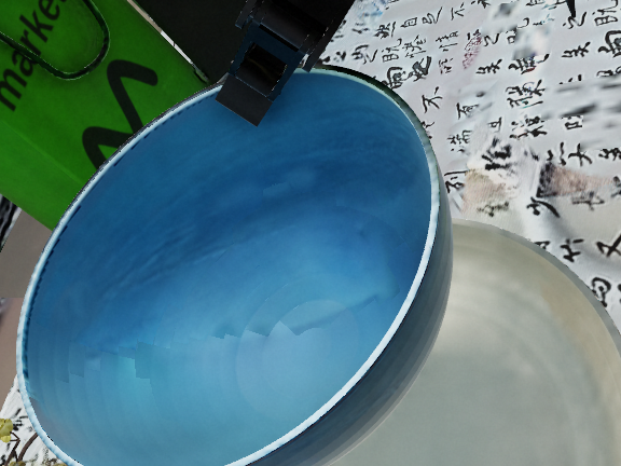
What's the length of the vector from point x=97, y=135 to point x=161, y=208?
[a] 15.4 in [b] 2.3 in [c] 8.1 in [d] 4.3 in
a
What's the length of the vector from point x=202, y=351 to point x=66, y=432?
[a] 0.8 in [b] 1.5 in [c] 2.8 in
c
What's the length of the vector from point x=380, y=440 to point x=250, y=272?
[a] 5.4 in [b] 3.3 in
b
